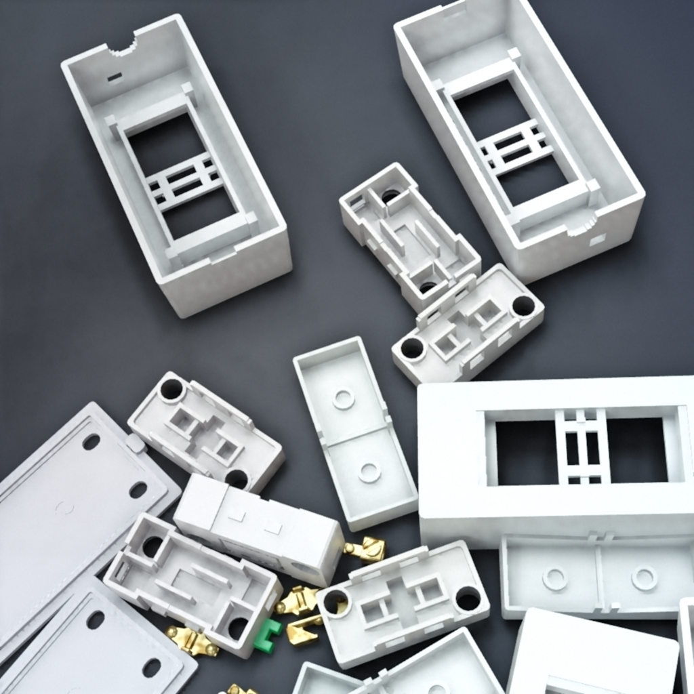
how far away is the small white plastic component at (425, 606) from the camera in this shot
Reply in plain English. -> The small white plastic component at (425, 606) lies at roughly 31.0 centimetres from the camera.
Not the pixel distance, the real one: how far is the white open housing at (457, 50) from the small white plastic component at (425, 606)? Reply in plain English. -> The Euclidean distance from the white open housing at (457, 50) to the small white plastic component at (425, 606) measures 16.4 centimetres.
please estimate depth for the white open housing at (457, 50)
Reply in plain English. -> The distance between the lens and the white open housing at (457, 50) is 38.5 centimetres.
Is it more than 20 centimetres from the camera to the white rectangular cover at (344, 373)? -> Yep
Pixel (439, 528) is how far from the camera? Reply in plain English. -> The depth at pixel (439, 528) is 31.5 centimetres.
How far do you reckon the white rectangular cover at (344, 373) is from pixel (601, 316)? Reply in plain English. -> As the crow flies, the white rectangular cover at (344, 373) to pixel (601, 316) is 6.9 centimetres.
